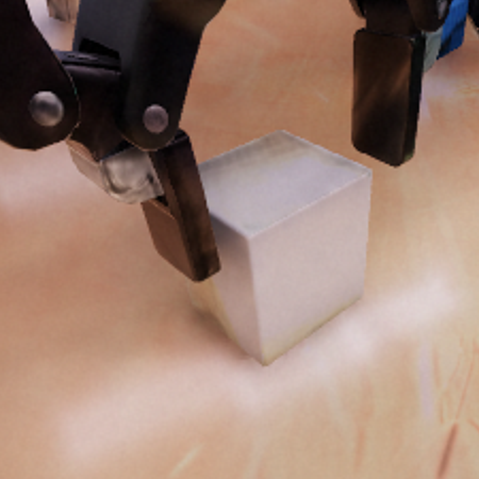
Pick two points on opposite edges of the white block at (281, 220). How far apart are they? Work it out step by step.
Real size ≈ 7.1 cm
Opposite edges: (265, 365), (291, 134)
Apparent size = √((291 - 265)² + (365 - 134)²) = 232 px
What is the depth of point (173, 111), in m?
0.093
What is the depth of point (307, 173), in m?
0.137
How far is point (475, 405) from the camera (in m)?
0.139
